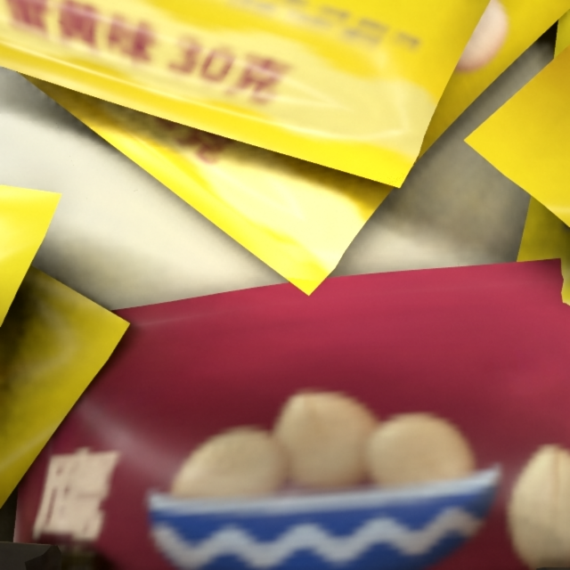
How distant is the point at [411, 505] from the point at [460, 65] (cm)? Number only.
Answer:
8.3
What distance is the point at [214, 354] from the camera at (cm)? Number only.
Answer:
9.6
Does the point at [460, 65] sit beyond the 12 cm mark from the camera? Write 1 for yes and 0 for no.
Answer:
0
